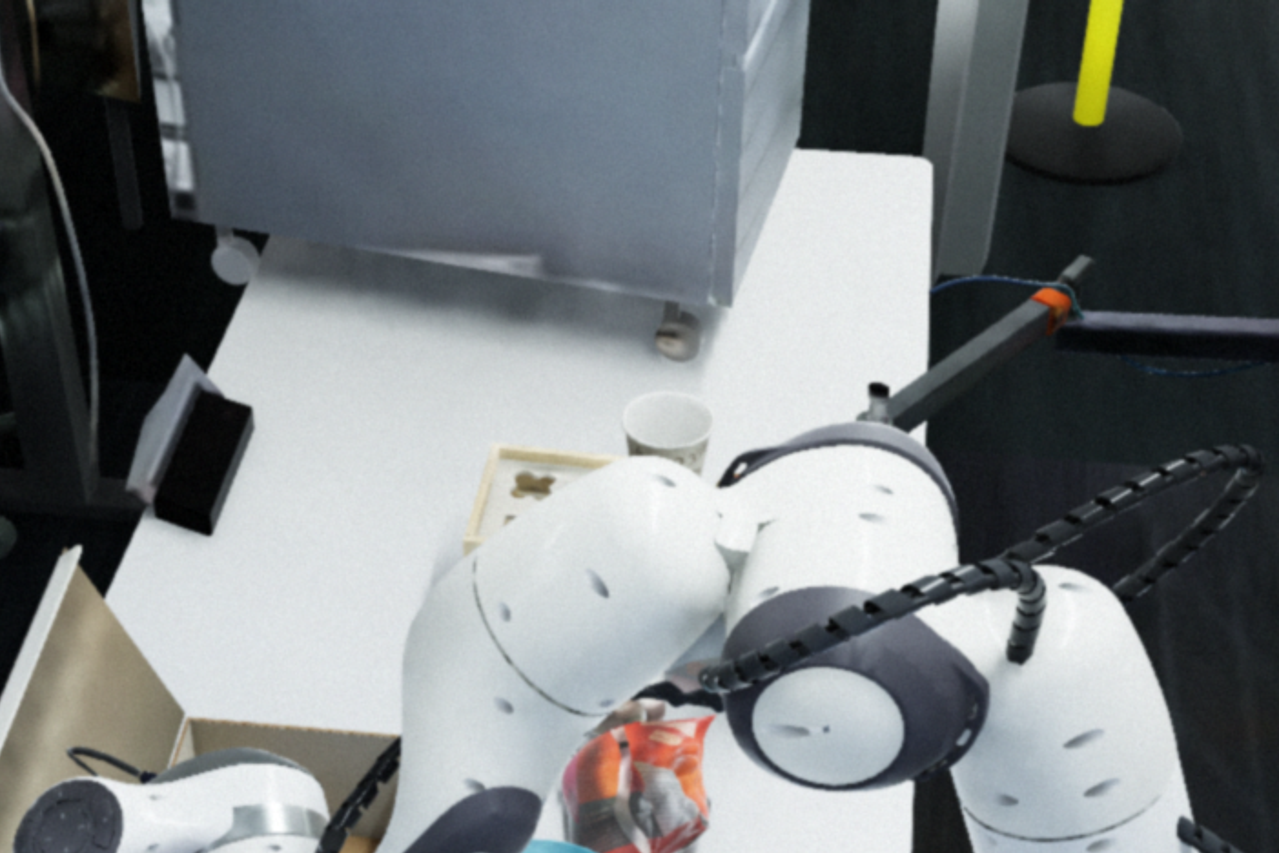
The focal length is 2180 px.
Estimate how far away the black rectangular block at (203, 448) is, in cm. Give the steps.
Actual size ≈ 11.1 cm
Edges: (142, 424), (240, 463)
Size in the image = sqrt((240 - 142)^2 + (463 - 424)^2) = 105 px
Distance from the camera = focal length * actual size / size in the image = 2180 * 11.1 / 105 = 230.5 cm
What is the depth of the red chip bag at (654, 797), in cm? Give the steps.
Actual size ≈ 11.7 cm
Edges: (566, 805), (706, 793)
Size in the image = sqrt((706 - 566)^2 + (805 - 793)^2) = 141 px
Distance from the camera = focal length * actual size / size in the image = 2180 * 11.7 / 141 = 180.9 cm
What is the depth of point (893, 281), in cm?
243.7
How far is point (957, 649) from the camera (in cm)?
100.5
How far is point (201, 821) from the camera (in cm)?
122.1
